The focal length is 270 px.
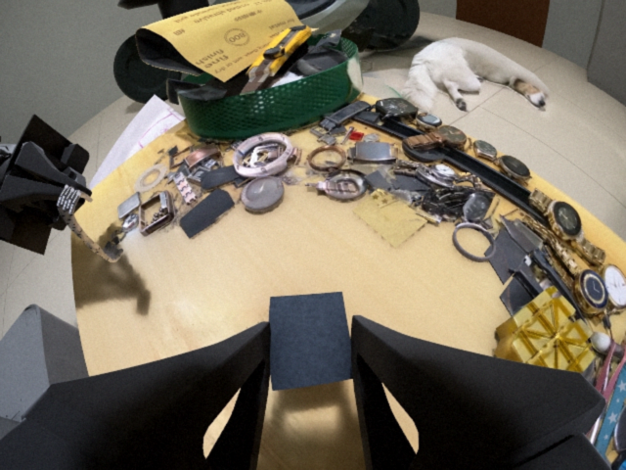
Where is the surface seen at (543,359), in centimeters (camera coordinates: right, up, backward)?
(12.5, -6.8, -10.0)

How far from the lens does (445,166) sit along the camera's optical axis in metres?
0.203

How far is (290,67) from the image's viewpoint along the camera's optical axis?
30.5 cm

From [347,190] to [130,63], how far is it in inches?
60.99

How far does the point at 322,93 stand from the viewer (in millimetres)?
277

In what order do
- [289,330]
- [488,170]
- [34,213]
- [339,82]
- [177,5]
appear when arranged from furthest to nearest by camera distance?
[177,5] > [339,82] > [488,170] > [34,213] > [289,330]

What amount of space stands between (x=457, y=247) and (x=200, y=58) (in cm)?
34.6

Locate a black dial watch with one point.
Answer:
(507,164)

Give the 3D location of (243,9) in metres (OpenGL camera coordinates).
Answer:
(-0.107, 0.344, -0.308)

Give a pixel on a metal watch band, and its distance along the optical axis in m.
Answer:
(72, 194), 0.106 m

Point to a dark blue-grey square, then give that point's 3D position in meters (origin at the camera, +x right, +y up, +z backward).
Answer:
[320, 348], at (0.003, -0.040, -0.091)

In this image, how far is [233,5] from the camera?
29.9 centimetres

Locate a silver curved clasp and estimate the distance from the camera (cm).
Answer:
[376, 153], 24.1 cm

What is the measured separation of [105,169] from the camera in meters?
0.547

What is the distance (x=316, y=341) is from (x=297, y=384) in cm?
1.7

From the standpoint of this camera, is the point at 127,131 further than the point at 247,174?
Yes

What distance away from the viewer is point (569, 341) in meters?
0.100

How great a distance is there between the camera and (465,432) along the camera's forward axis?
0.069ft

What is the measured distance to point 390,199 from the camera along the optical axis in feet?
0.687

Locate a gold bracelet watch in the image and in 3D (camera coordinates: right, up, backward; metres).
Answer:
(558, 223), at (0.197, 0.009, -0.157)

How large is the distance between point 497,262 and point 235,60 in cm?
34.9

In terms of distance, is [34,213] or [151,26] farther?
[151,26]
